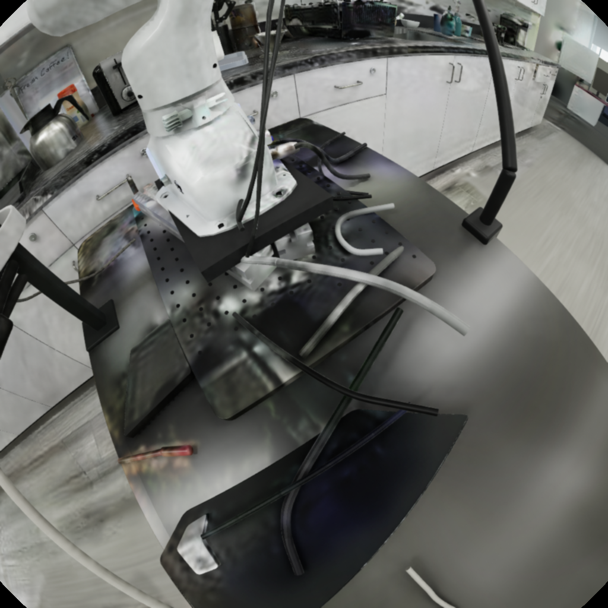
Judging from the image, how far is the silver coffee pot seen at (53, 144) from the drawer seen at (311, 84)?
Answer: 78.0 centimeters
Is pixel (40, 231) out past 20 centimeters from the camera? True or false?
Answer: true
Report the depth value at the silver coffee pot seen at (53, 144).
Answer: 46.3 centimeters
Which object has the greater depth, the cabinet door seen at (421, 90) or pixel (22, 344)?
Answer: the cabinet door seen at (421, 90)
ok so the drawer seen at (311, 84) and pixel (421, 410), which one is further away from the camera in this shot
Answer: the drawer seen at (311, 84)
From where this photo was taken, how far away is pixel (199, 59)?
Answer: 21.2 centimeters
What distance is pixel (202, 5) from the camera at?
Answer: 16.2 centimeters
